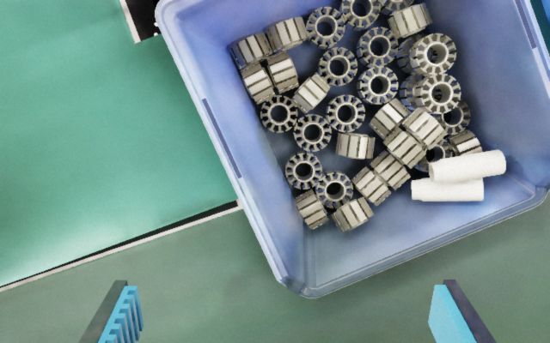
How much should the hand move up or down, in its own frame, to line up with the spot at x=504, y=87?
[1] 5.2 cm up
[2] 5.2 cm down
1

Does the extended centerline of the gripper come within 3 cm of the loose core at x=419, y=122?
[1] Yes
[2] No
2

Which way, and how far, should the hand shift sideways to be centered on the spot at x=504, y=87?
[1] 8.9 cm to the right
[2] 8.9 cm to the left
1

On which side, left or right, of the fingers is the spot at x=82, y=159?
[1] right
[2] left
2

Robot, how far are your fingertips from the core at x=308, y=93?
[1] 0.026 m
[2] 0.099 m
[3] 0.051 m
2

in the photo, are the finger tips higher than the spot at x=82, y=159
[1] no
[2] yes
1

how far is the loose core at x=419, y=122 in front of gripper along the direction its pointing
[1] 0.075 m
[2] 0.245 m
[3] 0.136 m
1

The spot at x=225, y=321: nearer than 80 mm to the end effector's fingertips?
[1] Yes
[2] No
2

